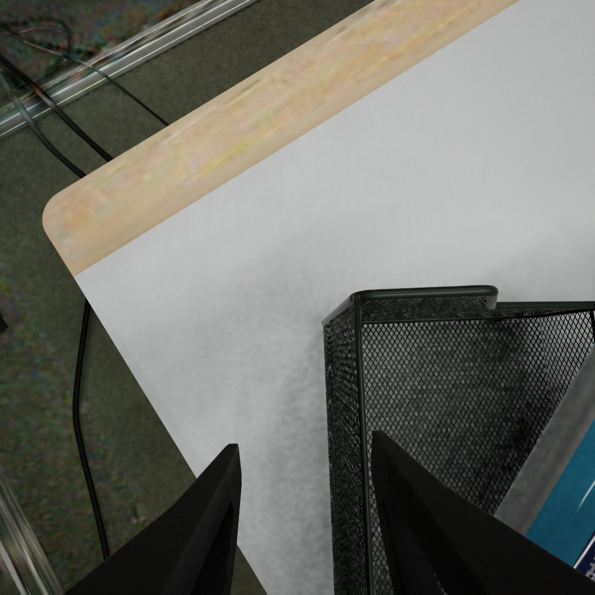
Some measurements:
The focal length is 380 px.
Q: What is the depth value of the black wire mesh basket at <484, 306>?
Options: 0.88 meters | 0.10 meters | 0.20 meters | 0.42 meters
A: 0.20 meters
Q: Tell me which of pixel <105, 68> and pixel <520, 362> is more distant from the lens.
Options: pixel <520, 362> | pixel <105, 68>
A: pixel <105, 68>
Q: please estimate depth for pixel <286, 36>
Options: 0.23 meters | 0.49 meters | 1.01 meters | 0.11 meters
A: 1.01 meters
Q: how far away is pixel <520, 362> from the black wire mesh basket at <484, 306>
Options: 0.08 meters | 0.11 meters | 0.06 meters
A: 0.11 meters
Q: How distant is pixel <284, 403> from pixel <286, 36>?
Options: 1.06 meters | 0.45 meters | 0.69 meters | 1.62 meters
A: 1.06 meters
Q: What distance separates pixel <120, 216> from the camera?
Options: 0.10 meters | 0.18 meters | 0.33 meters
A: 0.33 meters
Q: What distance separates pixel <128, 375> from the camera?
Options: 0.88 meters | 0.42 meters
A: 0.88 meters
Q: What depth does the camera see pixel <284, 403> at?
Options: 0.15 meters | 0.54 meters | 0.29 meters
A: 0.29 meters
